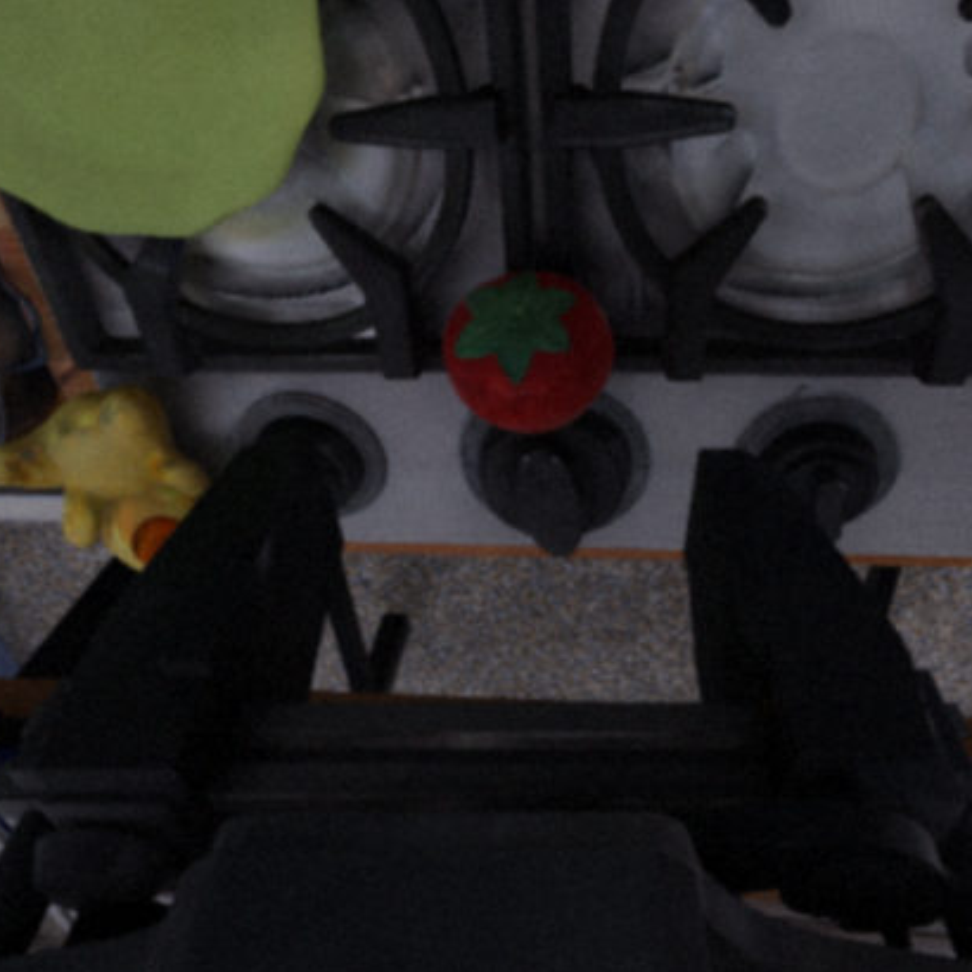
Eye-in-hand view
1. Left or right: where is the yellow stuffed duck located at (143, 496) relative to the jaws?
Left.
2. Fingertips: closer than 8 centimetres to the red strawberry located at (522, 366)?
Yes.
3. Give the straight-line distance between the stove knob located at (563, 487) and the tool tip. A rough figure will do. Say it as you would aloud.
Ten centimetres.
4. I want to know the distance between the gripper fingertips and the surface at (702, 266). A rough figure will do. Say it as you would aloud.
Nine centimetres.
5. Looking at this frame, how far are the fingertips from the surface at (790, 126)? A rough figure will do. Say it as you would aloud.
Eleven centimetres.
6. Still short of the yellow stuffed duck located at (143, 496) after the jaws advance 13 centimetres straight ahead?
No.
